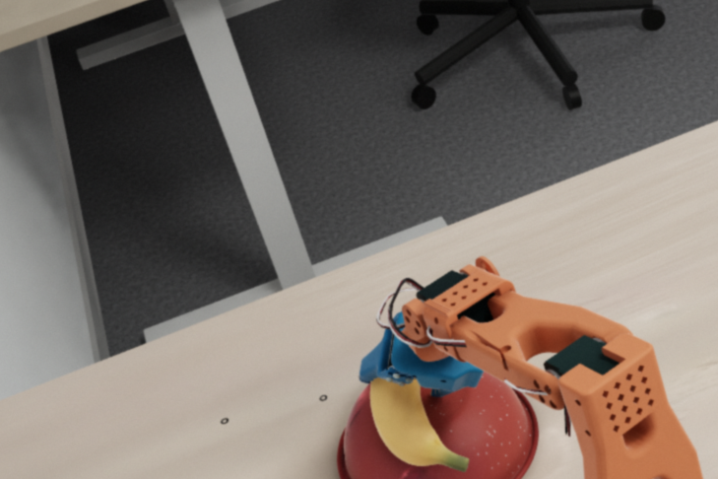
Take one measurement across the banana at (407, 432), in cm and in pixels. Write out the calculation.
Real size ≈ 3.6 cm
Endpoints: (387, 446), (428, 419)
Size in pixels = √((428 − 387)² + (446 − 419)²) = 49 px
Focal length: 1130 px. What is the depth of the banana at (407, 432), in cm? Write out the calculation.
Depth = focal length × real size ÷ size in pixels = 1130 × 3.6 ÷ 49 = 83.0 cm
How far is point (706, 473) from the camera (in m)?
0.836
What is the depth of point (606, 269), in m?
1.024
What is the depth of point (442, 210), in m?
2.409
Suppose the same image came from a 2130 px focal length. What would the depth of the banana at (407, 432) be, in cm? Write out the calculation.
Depth = focal length × real size ÷ size in pixels = 2130 × 3.6 ÷ 49 = 156.5 cm
